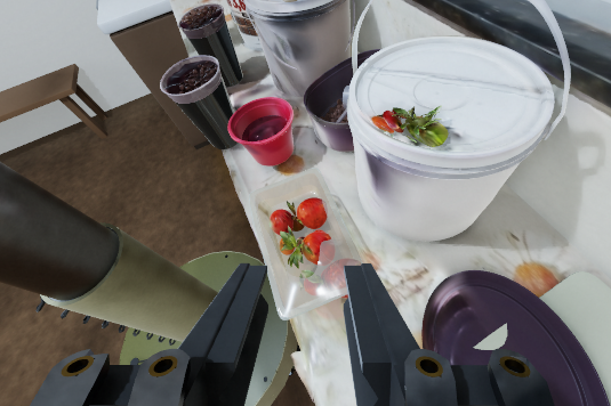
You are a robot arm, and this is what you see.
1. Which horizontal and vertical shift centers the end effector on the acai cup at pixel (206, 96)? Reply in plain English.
Needs 0.157 m left and 0.109 m up to point at the acai cup at pixel (206, 96).
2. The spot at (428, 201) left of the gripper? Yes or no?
no
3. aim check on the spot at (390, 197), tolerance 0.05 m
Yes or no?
no
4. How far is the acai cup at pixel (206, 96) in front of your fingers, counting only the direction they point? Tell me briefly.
0.331 m along the approach axis.
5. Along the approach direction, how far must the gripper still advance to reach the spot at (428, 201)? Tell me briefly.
Estimated 0.166 m.
